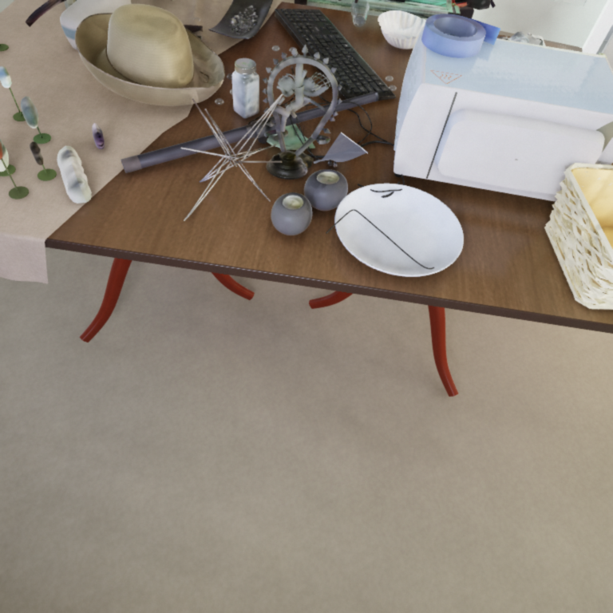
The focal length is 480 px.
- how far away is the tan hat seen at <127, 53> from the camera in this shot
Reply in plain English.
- The camera depth at the tan hat seen at <127, 53> is 1.0 metres.
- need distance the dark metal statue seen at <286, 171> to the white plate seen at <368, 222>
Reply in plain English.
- The distance from the dark metal statue seen at <286, 171> to the white plate seen at <368, 222> is 0.2 metres.
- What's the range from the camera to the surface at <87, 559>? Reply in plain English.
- The range from the camera to the surface at <87, 559> is 1.2 metres.
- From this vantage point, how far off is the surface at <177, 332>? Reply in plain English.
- The depth of the surface at <177, 332> is 1.6 metres.
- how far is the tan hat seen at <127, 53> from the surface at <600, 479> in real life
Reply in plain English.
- The direct distance between the surface at <600, 479> and the tan hat seen at <127, 53> works out to 1.7 metres.
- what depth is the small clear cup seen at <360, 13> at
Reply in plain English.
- Measured from the camera, the small clear cup seen at <360, 13> is 1.3 metres away.
